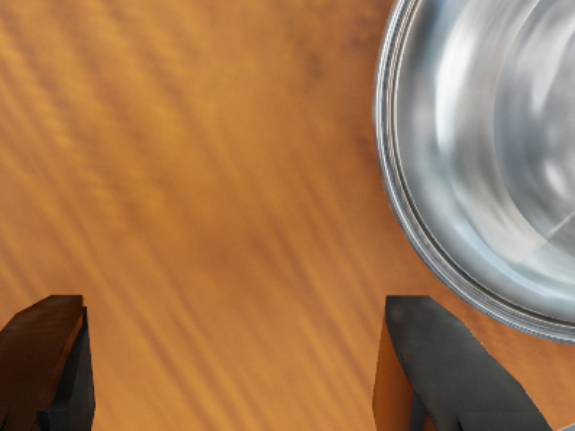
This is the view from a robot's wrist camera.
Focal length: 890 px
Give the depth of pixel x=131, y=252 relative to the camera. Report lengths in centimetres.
19.8cm
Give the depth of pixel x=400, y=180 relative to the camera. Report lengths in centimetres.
16.6cm
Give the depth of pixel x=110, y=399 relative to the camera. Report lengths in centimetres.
21.0cm
